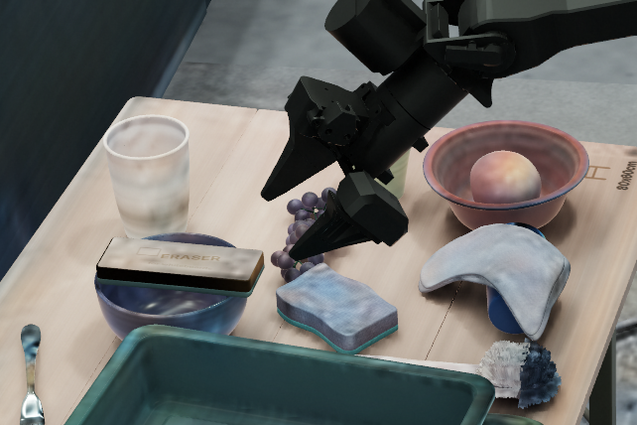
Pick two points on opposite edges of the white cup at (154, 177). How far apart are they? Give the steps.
Real span ≈ 7.8 cm
Endpoints: (110, 177), (189, 177)
Apparent span = 189 - 110 = 79 px
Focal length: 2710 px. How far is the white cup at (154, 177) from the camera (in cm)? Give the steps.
Distance = focal length · real span / apparent span = 2710 · 7.8 / 79 = 267.6 cm
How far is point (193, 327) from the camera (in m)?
2.486
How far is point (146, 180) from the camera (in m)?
2.651
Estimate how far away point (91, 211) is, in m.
2.773
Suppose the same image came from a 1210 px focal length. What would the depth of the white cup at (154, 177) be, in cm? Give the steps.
Distance = focal length · real span / apparent span = 1210 · 7.8 / 79 = 119.5 cm
